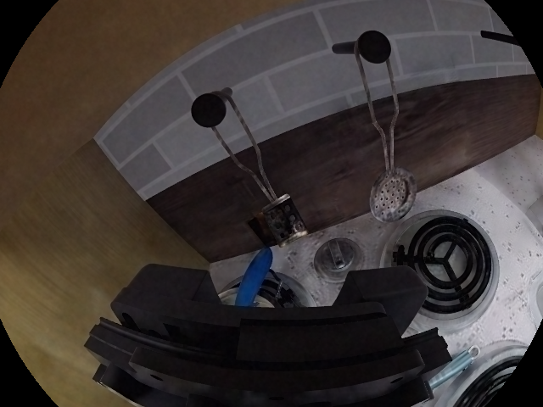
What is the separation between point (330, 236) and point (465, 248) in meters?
0.15

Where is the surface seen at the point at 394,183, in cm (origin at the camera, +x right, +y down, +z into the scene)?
(9.7, -1.6, 13.8)

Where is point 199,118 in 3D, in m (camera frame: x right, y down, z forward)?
(-0.037, -0.044, 0.093)

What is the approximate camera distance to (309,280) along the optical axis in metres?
0.20

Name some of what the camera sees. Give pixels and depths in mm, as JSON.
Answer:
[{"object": "stove knob", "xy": [338, 262], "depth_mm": 185}, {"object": "blue handled utensil", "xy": [249, 294], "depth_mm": 156}, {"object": "metal strainer", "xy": [401, 214], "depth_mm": 146}, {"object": "metal slotted spatula", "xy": [271, 209], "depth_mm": 162}]

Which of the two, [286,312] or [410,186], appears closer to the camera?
[286,312]

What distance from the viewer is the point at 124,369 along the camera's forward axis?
0.02 m

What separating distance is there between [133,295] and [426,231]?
8.96 inches

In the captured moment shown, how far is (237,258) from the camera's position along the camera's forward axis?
272 millimetres

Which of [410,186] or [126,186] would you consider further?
[126,186]

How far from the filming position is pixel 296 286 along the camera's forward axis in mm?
193

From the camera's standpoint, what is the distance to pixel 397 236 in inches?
7.04

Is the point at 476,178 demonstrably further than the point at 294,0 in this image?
Yes

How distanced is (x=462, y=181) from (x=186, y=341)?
12.62 inches

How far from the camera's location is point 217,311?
0.03 metres

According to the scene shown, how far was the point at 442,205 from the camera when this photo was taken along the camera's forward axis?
0.602 ft

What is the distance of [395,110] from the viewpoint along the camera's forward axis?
0.10m

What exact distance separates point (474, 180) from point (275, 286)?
11.64 inches
